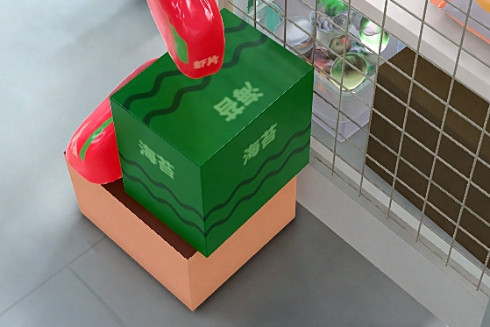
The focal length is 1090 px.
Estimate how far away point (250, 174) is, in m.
1.35
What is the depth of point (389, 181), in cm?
146.9
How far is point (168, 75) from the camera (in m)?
1.33
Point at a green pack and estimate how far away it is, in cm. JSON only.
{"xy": [184, 128], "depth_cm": 127.4}
